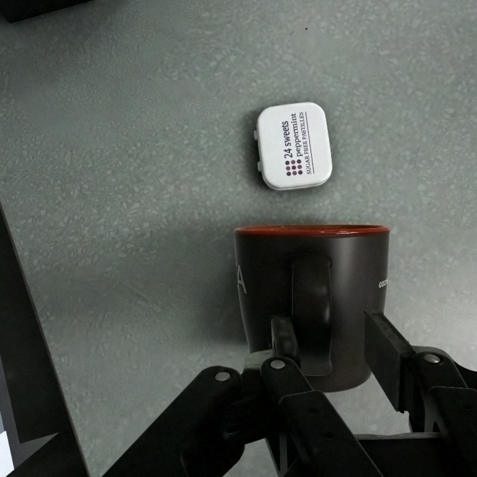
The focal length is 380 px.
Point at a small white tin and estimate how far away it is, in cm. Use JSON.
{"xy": [284, 142], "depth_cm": 26.2}
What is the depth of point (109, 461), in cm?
26.1
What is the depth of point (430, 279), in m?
0.265
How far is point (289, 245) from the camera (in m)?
0.183
